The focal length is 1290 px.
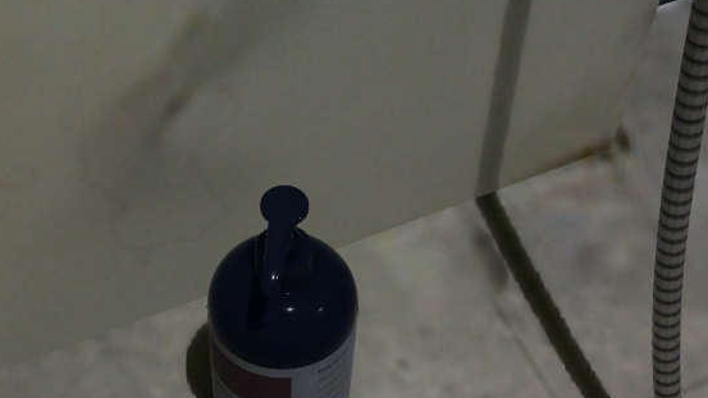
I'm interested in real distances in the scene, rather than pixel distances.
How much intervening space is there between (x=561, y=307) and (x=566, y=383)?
0.168ft

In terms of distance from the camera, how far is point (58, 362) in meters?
0.725

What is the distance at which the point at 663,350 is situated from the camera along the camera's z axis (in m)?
0.612

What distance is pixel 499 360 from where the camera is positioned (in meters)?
0.740

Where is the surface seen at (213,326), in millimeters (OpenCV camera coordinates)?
(-66, 60, 603)

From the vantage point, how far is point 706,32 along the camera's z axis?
1.609 feet

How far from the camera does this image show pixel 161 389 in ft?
2.356

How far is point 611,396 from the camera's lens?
2.393ft

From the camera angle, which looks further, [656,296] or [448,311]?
[448,311]

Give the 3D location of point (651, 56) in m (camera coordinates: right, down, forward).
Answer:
(0.207, -0.099, 0.893)

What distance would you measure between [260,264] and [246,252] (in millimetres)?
28

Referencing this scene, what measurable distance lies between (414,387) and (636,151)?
0.234m

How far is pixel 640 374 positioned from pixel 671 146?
0.786 ft

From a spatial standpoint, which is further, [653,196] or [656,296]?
[653,196]

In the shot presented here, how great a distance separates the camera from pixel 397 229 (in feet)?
2.599

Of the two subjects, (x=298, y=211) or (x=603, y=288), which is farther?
(x=603, y=288)

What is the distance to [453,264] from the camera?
0.779 m
